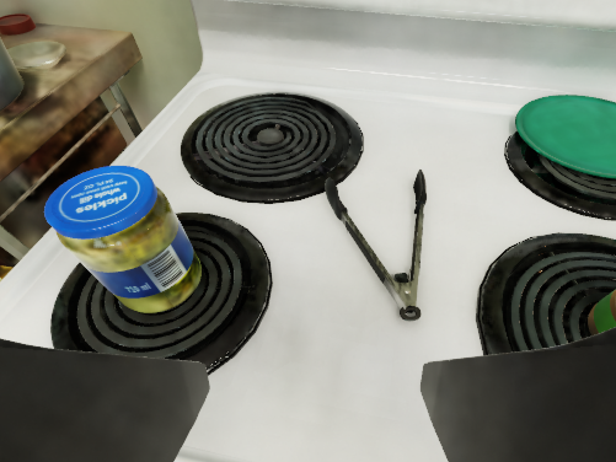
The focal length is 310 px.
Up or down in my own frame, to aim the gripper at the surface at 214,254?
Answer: down
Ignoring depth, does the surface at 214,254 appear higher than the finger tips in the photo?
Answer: yes
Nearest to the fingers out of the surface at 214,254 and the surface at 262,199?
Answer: surface at 214,254
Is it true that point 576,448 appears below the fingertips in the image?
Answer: yes
